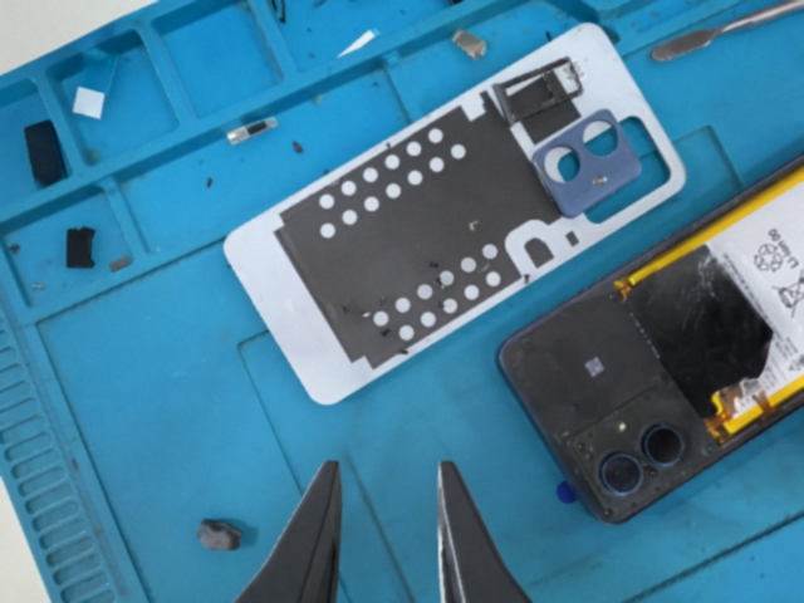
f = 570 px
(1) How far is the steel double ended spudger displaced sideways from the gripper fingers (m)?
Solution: 0.102 m to the right
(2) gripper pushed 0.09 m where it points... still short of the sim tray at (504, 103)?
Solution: yes
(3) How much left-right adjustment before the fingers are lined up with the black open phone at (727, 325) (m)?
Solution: 0.113 m to the right
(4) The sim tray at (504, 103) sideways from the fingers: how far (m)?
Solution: 0.040 m to the right
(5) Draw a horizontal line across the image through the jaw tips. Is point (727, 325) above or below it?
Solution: above
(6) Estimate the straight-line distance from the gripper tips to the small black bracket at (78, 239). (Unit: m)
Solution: about 0.152 m
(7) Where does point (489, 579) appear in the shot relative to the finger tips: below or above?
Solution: below
